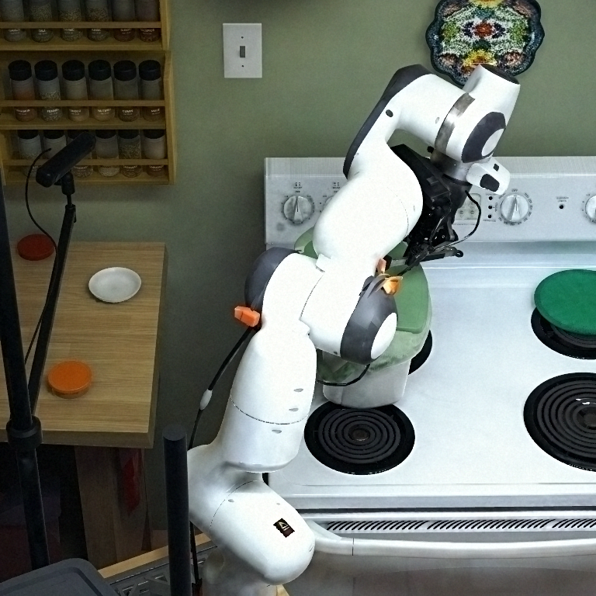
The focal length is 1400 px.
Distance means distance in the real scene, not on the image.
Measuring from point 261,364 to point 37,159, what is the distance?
2.810 ft

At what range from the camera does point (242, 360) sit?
186.0cm

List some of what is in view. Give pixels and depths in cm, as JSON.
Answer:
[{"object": "small orange container", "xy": [74, 386], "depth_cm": 246.9}, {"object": "stove knob", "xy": [298, 214], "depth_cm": 259.9}, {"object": "spice jar", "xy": [157, 92], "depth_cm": 253.8}]

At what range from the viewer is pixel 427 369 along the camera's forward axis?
8.377ft

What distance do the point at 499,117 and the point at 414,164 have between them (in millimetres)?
161

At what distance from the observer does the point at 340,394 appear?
2.442m

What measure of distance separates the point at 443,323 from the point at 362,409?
0.295m

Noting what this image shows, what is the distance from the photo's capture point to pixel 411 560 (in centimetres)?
241.7

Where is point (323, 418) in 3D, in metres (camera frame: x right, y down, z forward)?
(0.045, 0.210, 2.436)

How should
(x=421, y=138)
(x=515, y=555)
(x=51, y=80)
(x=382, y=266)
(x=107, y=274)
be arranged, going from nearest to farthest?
(x=382, y=266)
(x=421, y=138)
(x=515, y=555)
(x=51, y=80)
(x=107, y=274)

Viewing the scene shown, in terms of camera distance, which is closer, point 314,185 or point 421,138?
point 421,138

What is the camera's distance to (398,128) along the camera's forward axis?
6.910 ft

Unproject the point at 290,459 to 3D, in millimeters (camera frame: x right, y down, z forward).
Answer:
(-10, 219, 1901)

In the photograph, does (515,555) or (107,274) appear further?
(107,274)

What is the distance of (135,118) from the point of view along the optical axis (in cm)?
257.3

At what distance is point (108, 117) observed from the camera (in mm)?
2569

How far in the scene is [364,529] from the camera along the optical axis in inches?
93.16

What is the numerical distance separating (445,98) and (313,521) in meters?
0.748
